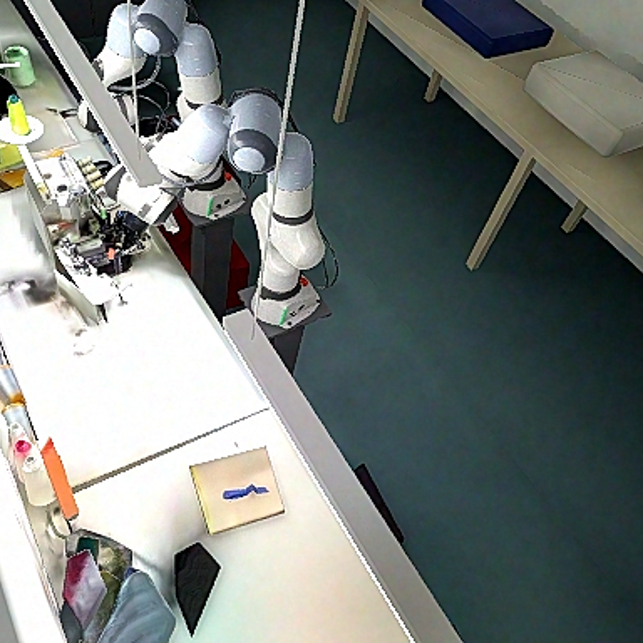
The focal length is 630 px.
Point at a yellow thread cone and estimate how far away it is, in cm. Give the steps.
Position in the image: (12, 102)
Edge pixels: (10, 96), (22, 133)
Size in the image = √((22 - 10)² + (133 - 96)²) = 39 px
Actual size ≈ 11.6 cm
Distance from the camera = focal length × actual size / size in the image = 630 × 11.6 / 39 = 187.4 cm
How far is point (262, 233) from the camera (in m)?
1.69
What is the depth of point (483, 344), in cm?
305.1
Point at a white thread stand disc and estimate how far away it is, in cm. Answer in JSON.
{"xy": [0, 131], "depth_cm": 196.9}
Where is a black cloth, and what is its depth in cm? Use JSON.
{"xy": [198, 561], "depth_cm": 142.8}
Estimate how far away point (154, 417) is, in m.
1.65
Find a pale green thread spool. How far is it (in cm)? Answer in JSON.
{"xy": [19, 57], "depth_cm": 233.3}
